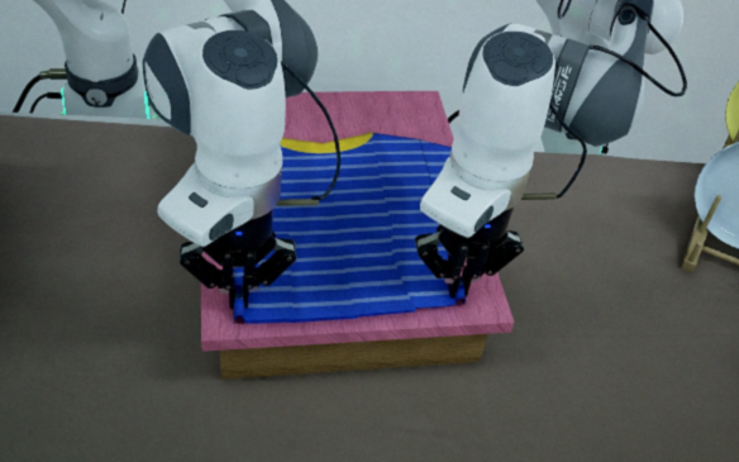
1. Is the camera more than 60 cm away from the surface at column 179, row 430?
Yes
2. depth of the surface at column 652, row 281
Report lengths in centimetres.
129.1 cm
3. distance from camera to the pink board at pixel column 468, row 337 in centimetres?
111.2 cm
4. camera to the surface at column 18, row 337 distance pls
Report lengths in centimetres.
112.1 cm
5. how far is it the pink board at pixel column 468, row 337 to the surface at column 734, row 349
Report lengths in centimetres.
40.1 cm
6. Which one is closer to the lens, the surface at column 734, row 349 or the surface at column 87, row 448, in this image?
The surface at column 87, row 448
